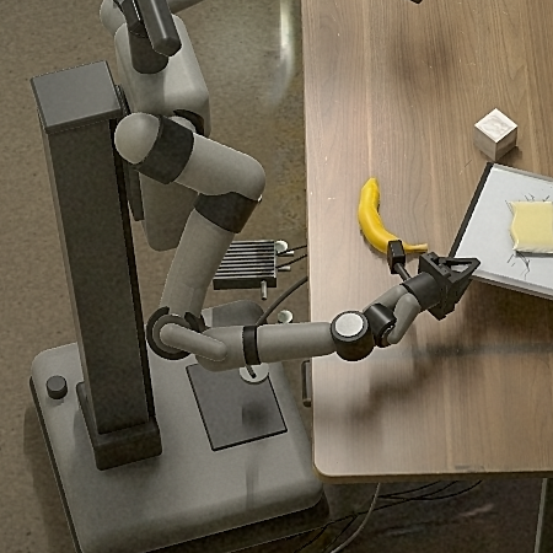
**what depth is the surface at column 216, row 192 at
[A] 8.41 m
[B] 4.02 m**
B

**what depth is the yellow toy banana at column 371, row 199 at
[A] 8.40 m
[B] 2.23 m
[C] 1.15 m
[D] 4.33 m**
D

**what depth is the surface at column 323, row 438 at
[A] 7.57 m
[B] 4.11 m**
B

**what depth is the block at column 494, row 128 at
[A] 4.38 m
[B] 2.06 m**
A

